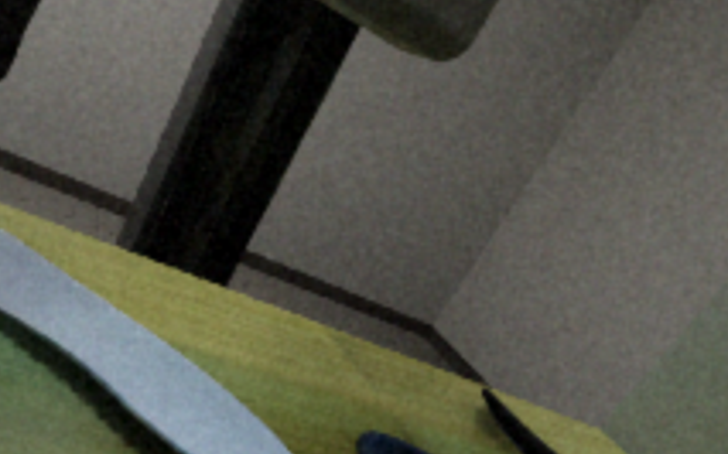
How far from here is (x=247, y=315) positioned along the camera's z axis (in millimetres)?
408

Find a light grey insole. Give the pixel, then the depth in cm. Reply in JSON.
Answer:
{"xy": [93, 322], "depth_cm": 26.5}

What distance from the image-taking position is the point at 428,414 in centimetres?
42.0

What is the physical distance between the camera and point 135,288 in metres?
0.350

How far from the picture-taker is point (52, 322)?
0.801ft

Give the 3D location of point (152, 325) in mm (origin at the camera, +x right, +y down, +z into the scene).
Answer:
(-114, 53, 318)

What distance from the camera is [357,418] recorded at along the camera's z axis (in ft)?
1.156

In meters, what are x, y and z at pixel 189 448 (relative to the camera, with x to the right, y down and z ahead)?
(-0.063, 0.079, 0.210)

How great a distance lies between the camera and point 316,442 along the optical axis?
30.0 centimetres

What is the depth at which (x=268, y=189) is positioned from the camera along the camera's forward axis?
1.903ft

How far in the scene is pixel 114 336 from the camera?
0.864ft
